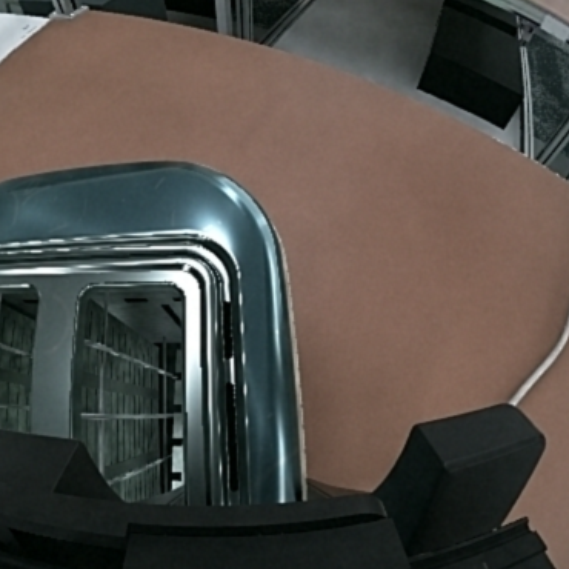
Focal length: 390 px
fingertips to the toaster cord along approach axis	0.130 m
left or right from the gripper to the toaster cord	right
